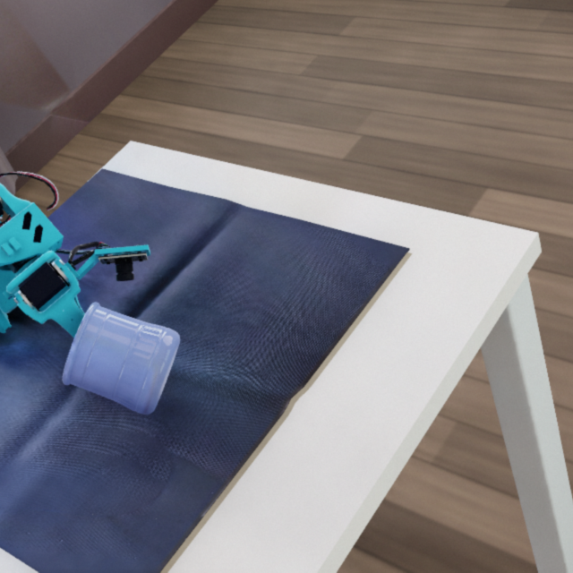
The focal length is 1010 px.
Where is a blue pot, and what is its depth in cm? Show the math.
Location: (102, 364)
Edge pixels: (73, 340), (168, 375)
Size in the image = sqrt((168 - 73)^2 + (375 - 340)^2) = 101 px
Physical size: about 7.6 cm
Depth = focal length * physical size / size in the image = 1010 * 7.6 / 101 = 76.0 cm
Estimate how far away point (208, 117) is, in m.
2.54
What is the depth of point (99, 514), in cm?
76.9
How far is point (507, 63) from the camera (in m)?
2.29
